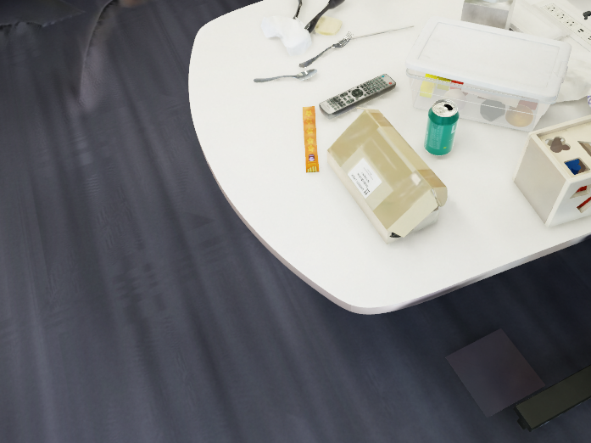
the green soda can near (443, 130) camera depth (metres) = 1.16
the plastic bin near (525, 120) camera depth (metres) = 1.22
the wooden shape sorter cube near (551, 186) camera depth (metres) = 1.04
